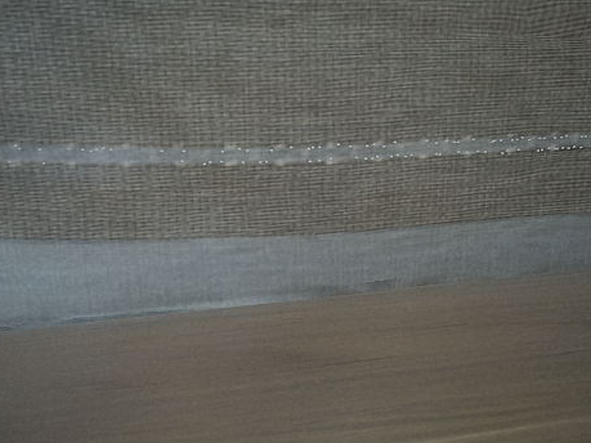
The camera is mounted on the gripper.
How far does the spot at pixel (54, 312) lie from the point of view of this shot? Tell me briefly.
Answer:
I'd estimate 18.6in.
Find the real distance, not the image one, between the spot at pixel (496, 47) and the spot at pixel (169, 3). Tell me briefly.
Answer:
Estimated: 7.9in.
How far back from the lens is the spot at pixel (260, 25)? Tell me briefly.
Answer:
It's 17.4in away.
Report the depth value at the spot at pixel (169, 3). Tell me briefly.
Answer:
Roughly 16.9in from the viewpoint.
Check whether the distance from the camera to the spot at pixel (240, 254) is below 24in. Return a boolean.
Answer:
True
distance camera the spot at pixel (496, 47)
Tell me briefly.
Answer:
The camera is 18.8in from the spot at pixel (496, 47).
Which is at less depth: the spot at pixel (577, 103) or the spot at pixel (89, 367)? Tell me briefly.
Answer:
It looks like the spot at pixel (89, 367) is nearer.
